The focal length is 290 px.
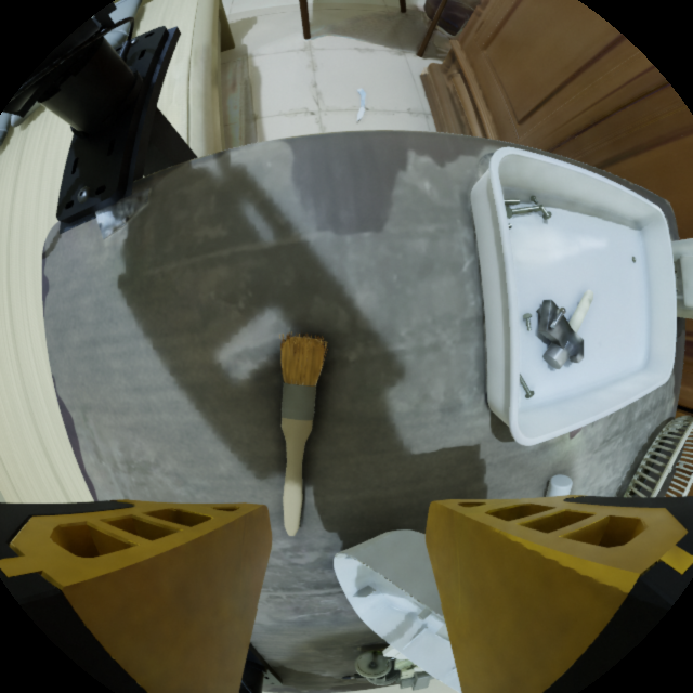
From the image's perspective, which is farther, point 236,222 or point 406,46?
point 406,46

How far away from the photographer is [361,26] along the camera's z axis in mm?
803

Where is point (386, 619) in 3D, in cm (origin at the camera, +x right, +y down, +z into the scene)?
(3.6, 24.7, 17.4)

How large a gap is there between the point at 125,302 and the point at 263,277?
0.096 metres

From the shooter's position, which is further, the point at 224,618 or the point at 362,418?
the point at 362,418

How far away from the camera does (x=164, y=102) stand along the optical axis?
1.272 feet

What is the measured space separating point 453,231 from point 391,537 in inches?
7.15

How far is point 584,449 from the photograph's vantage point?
7.46 inches

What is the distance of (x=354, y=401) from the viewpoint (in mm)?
163

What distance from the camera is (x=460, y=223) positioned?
156 mm

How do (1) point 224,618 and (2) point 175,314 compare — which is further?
(2) point 175,314

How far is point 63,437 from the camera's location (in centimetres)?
45.8

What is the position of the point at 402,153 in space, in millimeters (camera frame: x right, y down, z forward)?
(34, -119, 147)

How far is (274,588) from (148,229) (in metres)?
0.290

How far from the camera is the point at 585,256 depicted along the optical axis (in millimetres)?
164

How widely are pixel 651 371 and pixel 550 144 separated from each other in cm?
60.9

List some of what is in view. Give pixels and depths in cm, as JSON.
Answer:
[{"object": "cream fan guard", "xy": [636, 485], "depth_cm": 20.5}, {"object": "small bristle brush", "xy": [310, 361], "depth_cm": 14.8}]

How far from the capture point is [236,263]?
148 millimetres
